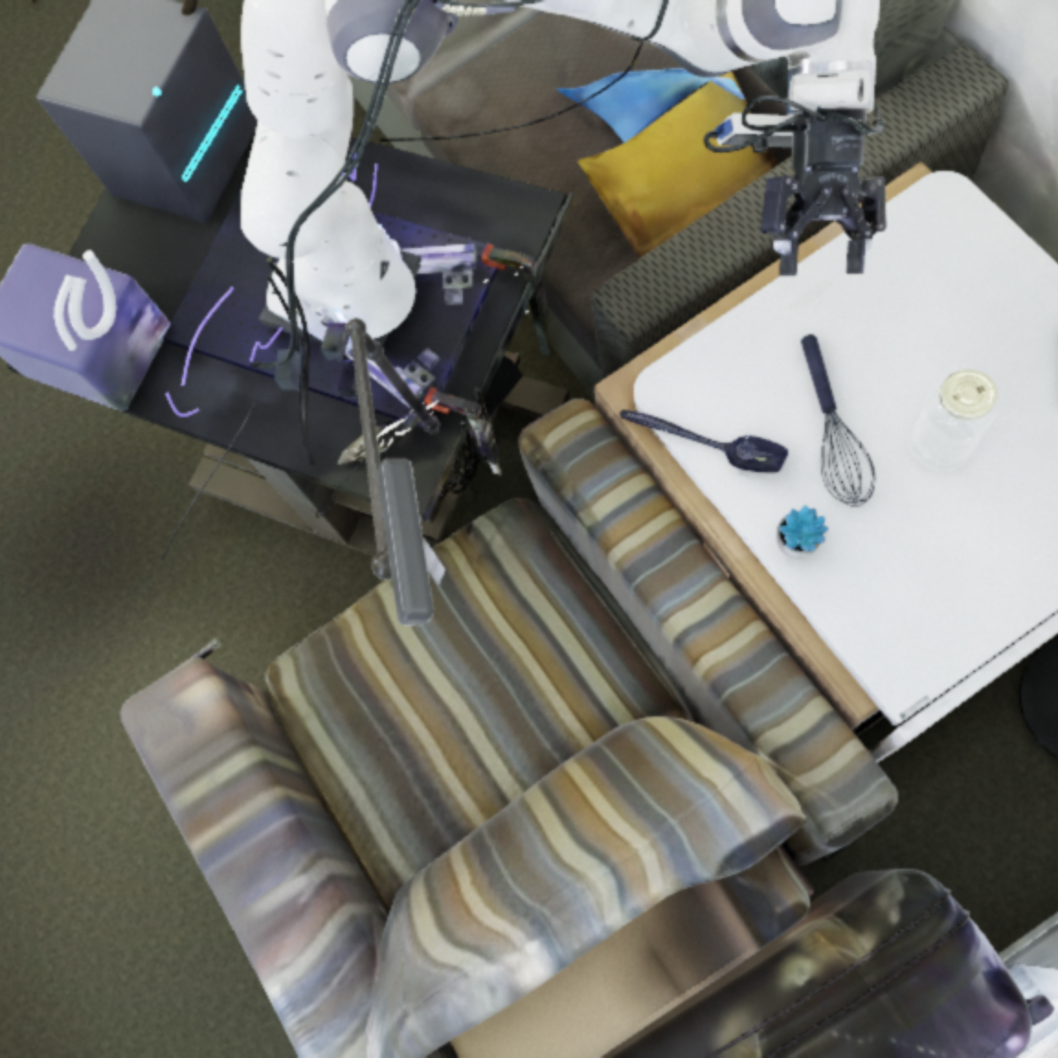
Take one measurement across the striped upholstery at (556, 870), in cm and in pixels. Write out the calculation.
Real size: about 58.0 cm
Endpoints: (380, 973), (756, 754)
Size in the image = sqrt((756 - 380)^2 + (973 - 754)^2) = 435 px
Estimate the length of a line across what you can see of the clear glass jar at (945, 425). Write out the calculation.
Real size: about 8.5 cm
Endpoints: (920, 413), (978, 442)
Size in the image = sqrt((978 - 920)^2 + (442 - 413)^2) = 65 px
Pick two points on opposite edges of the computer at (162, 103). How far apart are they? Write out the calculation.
Real size: about 30.6 cm
Endpoints: (62, 50), (246, 148)
Size in the image = sqrt((246 - 62)^2 + (148 - 50)^2) = 208 px
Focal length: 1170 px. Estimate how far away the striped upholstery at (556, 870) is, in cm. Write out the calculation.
Distance = focal length * real size / size in the image = 1170 * 58.0 / 435 = 156.0 cm
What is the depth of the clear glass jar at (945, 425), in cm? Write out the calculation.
Distance = focal length * real size / size in the image = 1170 * 8.5 / 65 = 153.0 cm
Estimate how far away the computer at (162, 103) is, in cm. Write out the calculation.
Distance = focal length * real size / size in the image = 1170 * 30.6 / 208 = 172.1 cm
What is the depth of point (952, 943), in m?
1.610
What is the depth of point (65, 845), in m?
2.365
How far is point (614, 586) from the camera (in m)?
1.848
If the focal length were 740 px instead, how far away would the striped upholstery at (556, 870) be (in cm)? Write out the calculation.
Distance = focal length * real size / size in the image = 740 * 58.0 / 435 = 98.7 cm
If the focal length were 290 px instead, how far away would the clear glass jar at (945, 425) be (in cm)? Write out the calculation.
Distance = focal length * real size / size in the image = 290 * 8.5 / 65 = 37.9 cm
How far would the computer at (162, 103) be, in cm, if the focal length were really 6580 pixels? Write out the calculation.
Distance = focal length * real size / size in the image = 6580 * 30.6 / 208 = 968.0 cm
